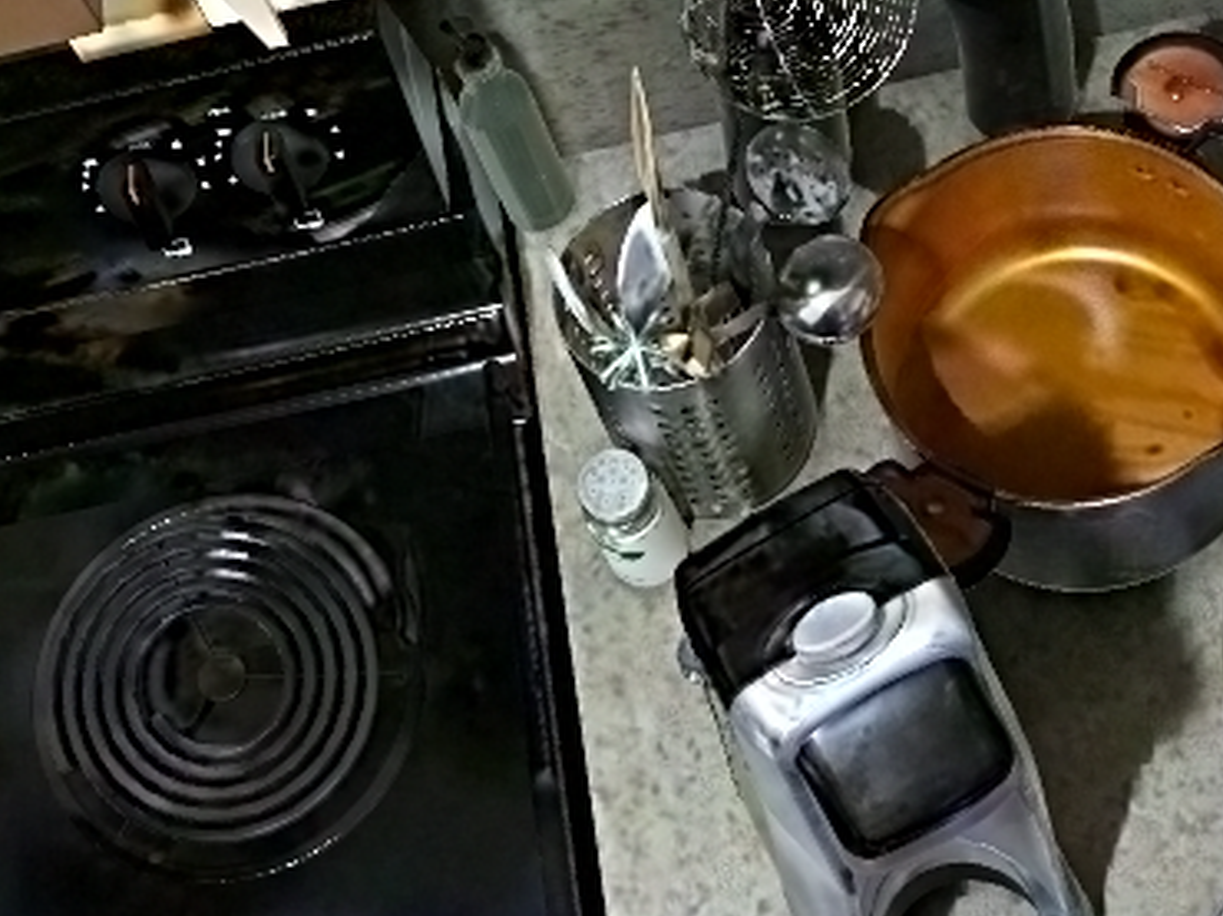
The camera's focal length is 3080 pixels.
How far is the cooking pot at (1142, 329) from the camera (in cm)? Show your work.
Actual span ≈ 25.3 cm
Opposite edges: (1060, 126), (1085, 591)
Span in pixels = sqrt((1085 - 1060)^2 + (591 - 126)^2) = 466 px
Depth = focal length * actual span / span in pixels = 3080 * 25.3 / 466 = 167.2 cm
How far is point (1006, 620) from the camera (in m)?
1.694
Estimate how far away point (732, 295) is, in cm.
163.4
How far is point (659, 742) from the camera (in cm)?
169.4
